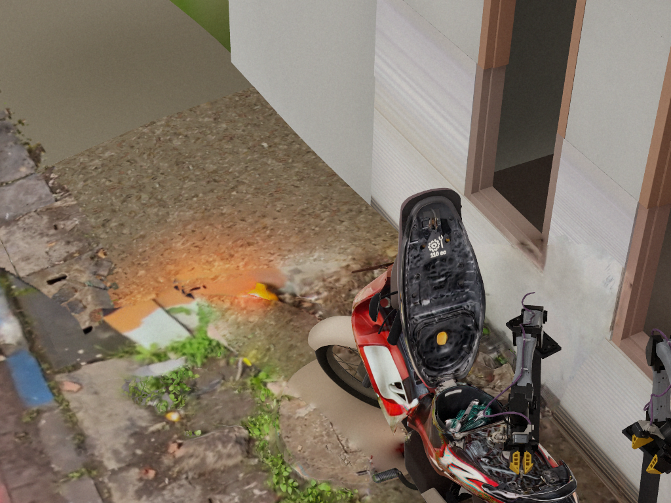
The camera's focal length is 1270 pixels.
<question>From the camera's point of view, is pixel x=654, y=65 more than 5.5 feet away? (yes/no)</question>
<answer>Yes</answer>
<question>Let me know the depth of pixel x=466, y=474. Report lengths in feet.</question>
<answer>13.1 feet</answer>
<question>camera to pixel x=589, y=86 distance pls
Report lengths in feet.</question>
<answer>13.7 feet</answer>
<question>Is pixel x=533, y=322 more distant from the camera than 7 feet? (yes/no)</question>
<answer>Yes</answer>
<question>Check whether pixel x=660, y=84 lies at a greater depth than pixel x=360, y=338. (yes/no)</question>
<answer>No</answer>
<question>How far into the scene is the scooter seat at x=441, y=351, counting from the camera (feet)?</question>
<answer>14.1 feet</answer>
